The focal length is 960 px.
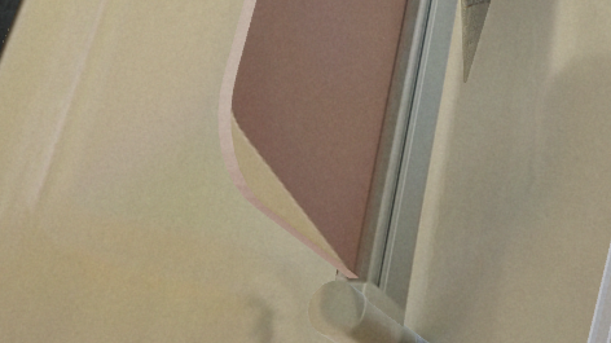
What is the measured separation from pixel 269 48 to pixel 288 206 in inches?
3.77

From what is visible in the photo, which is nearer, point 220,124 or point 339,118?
point 220,124

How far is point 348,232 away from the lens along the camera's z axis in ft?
2.14

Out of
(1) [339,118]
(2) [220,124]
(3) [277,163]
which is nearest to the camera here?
(2) [220,124]

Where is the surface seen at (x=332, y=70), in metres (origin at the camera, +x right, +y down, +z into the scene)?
(0.018, -0.067, 0.636)

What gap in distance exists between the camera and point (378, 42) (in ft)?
2.28

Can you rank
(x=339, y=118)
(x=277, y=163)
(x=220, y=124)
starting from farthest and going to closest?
(x=339, y=118) > (x=277, y=163) > (x=220, y=124)

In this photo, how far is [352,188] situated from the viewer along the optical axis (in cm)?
65.8

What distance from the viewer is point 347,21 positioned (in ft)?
2.15

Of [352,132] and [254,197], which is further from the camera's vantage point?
[352,132]

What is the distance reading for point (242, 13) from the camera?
562mm

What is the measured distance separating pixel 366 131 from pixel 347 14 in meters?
0.08

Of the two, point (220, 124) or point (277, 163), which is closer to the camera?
point (220, 124)

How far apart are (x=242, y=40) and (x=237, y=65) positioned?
1.6cm

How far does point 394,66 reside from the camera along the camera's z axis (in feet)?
2.35

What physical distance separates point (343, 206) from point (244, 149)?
121 mm

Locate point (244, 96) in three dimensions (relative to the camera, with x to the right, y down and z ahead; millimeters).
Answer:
(-35, -43, 549)

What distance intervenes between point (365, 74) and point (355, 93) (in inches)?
0.86

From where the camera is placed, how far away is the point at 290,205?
589 millimetres

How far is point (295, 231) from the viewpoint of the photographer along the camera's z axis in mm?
597

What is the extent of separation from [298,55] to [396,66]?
0.14 metres

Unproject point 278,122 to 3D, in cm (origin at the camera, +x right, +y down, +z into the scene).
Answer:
(-1.6, -2.9, 58.0)

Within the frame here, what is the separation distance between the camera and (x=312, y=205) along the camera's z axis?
2.007 feet
